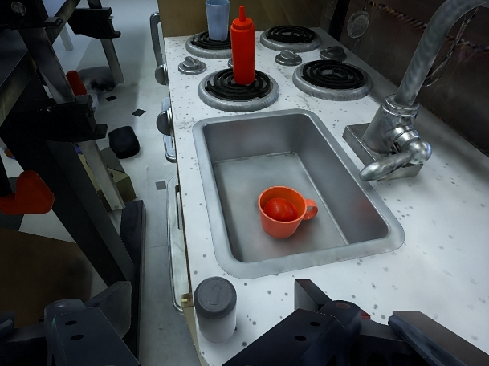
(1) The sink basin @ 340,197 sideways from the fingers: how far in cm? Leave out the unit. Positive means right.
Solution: +14.4
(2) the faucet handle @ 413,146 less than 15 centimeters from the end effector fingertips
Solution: No
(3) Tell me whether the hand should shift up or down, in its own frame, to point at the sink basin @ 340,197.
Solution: up
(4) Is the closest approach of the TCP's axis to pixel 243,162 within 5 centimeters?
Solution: No
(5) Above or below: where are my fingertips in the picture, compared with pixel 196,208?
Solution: Below
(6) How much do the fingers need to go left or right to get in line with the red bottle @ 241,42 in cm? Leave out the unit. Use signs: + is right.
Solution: +2.2
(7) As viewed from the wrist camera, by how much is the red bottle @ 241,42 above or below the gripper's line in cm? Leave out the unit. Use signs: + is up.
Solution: +27.4
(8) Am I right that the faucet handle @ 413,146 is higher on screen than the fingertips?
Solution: Yes
